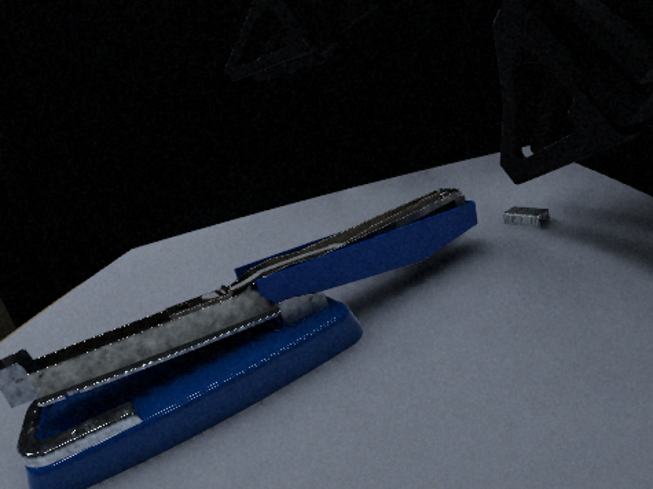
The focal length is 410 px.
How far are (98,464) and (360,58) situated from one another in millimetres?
1284

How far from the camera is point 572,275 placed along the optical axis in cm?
14.4

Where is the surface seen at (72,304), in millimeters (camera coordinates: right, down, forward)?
(-232, 52, 326)

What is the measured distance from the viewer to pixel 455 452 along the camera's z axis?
8.5 centimetres

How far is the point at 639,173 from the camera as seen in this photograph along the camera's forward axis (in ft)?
4.08

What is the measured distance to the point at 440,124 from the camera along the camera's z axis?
126.7cm

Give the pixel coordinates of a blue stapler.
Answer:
(105, 379)

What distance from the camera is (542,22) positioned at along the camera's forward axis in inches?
4.70

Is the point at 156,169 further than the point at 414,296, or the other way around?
the point at 156,169

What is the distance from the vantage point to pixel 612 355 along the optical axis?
9.7cm

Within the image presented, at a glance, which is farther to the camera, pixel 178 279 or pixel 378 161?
pixel 378 161

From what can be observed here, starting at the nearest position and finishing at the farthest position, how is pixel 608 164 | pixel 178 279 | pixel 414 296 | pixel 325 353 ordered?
pixel 325 353 < pixel 414 296 < pixel 178 279 < pixel 608 164

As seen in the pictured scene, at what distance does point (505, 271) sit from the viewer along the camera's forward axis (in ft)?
0.54

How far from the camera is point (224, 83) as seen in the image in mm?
1202

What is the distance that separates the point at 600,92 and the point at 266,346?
14.3 centimetres

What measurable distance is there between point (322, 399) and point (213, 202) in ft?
4.05

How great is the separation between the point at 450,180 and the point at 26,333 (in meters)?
0.39

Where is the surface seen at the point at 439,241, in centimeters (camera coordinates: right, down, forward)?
(5.0, -0.2, 17.9)
